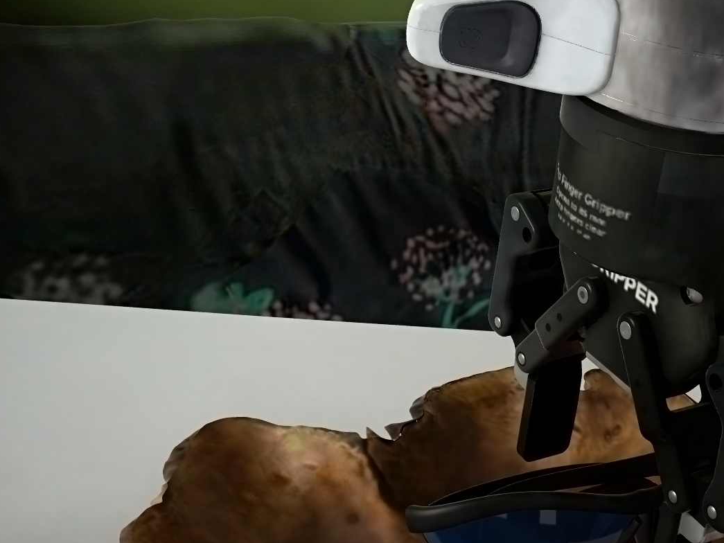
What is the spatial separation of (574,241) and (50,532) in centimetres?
27.6

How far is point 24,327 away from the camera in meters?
0.764

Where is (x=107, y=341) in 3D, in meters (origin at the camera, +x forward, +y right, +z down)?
(0.759, -0.131, 0.036)

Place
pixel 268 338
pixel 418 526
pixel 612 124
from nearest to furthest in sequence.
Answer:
pixel 612 124 → pixel 418 526 → pixel 268 338

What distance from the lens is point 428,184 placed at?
1125 mm

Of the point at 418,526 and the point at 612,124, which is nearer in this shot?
the point at 612,124

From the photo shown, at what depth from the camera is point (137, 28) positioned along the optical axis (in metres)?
1.219

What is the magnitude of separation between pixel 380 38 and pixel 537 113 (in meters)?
0.149

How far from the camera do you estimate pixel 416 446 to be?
623mm

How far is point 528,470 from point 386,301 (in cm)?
48.9

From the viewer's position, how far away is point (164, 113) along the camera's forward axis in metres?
1.130

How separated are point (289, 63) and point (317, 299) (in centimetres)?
19.7

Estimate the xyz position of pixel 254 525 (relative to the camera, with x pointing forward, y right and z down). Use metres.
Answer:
(0.579, -0.042, 0.100)

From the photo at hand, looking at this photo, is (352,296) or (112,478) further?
(352,296)

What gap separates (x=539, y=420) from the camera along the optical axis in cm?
56.5

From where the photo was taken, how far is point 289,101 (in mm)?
1136

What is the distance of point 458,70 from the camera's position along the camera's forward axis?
45.5 cm
